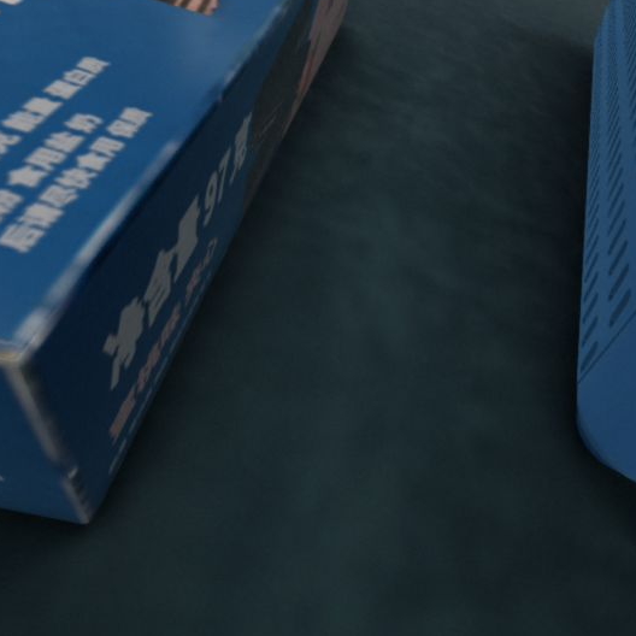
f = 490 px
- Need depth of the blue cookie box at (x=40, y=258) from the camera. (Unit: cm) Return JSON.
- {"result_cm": 5.1}
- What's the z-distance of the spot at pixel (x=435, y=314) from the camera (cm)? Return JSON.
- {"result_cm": 12.6}
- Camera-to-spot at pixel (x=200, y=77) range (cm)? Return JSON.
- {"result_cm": 7.2}
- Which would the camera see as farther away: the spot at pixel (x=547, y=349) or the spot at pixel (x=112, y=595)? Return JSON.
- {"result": "spot at pixel (x=547, y=349)"}
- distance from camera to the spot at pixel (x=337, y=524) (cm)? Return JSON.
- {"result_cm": 9.4}
